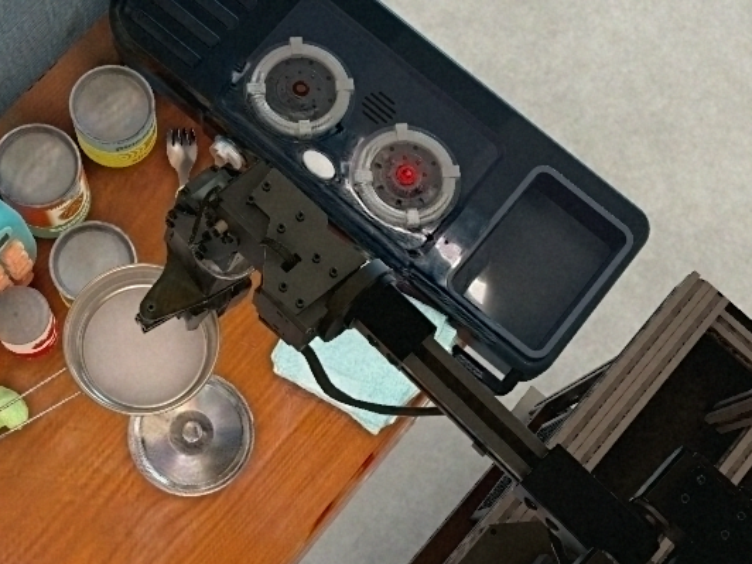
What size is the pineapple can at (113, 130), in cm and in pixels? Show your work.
Physical size: about 8.2 cm
Edge pixels: (107, 65), (117, 166)
Size in pixels = sqrt((117 - 107)^2 + (166 - 65)^2) = 101 px
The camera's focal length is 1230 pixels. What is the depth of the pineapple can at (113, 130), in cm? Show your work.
Depth = focal length * physical size / size in pixels = 1230 * 8.2 / 101 = 99.9 cm
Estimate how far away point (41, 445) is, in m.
0.95
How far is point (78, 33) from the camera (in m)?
1.05
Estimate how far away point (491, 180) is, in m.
1.01
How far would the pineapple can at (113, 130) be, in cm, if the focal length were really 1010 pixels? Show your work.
Depth = focal length * physical size / size in pixels = 1010 * 8.2 / 101 = 82.0 cm
